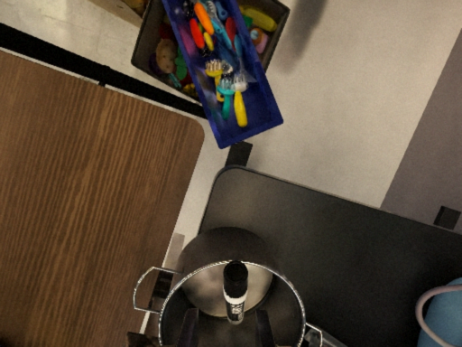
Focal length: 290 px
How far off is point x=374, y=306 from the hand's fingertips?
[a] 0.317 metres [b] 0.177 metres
b
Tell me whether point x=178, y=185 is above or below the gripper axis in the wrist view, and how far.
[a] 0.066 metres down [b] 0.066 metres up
b
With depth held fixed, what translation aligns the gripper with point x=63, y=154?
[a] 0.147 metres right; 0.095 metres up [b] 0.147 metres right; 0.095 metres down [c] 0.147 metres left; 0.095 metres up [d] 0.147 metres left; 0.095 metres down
c
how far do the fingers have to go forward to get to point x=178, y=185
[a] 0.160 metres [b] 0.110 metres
b
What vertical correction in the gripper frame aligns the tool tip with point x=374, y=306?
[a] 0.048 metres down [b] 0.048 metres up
a
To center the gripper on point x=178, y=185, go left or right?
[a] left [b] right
a
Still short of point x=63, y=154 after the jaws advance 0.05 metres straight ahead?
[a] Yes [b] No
a
